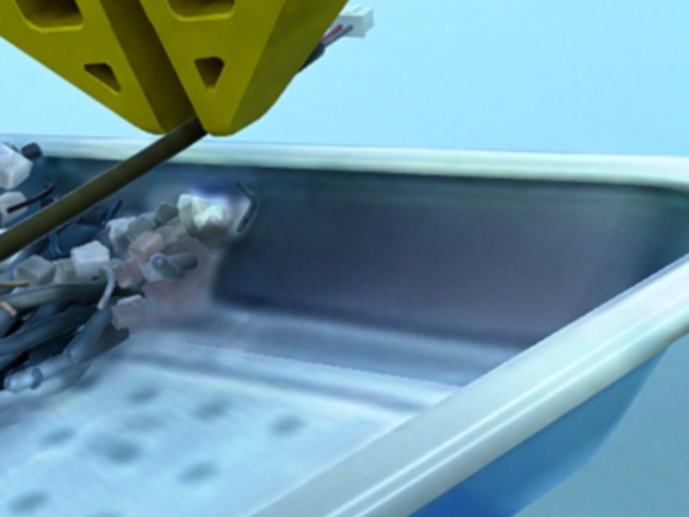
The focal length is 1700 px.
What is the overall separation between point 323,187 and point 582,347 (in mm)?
126

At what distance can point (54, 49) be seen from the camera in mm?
247

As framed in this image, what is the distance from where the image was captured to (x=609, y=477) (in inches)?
51.48

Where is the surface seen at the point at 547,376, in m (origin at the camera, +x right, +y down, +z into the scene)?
(0.023, 0.013, 0.192)

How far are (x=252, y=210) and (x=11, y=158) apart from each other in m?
0.06

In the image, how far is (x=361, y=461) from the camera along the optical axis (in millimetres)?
177

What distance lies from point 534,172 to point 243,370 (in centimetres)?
6.4

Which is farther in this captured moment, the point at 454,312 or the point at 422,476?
the point at 454,312

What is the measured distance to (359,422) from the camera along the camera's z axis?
27.2 centimetres

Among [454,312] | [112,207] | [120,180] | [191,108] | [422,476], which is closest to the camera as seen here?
[422,476]

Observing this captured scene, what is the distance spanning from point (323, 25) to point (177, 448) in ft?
0.24

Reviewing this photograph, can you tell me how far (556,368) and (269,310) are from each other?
13.0 cm

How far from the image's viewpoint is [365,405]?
27.9cm

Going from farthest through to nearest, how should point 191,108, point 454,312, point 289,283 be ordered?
point 289,283 > point 454,312 > point 191,108

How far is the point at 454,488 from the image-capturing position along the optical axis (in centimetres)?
20.7

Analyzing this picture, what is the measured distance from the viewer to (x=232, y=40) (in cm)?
23.2

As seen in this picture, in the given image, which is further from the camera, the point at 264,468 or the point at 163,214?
the point at 163,214

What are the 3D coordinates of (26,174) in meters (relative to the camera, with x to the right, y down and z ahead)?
(-0.065, -0.017, 0.346)

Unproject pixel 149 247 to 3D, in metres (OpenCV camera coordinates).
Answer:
(-0.037, -0.002, 0.319)

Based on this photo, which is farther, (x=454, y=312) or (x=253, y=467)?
(x=454, y=312)

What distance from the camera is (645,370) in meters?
0.24

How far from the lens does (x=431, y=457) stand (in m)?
0.18

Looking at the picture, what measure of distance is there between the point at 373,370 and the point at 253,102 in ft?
0.22
